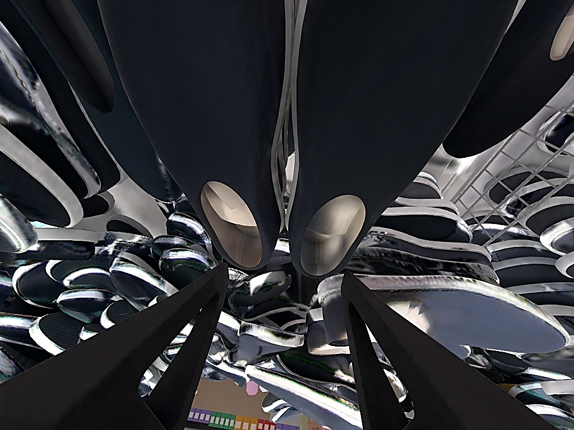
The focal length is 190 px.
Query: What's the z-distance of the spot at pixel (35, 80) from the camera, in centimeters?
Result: It's roughly 17.7 centimeters from the lens.
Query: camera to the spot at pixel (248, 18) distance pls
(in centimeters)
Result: Depth: 7.5 centimeters.
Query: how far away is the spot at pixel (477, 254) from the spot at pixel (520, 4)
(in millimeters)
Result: I get 295 millimeters.
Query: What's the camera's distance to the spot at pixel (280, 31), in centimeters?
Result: 9.2 centimeters, roughly.
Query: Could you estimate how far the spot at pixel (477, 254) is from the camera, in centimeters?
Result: 27.0 centimeters from the camera.
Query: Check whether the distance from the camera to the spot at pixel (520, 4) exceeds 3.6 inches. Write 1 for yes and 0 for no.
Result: 1
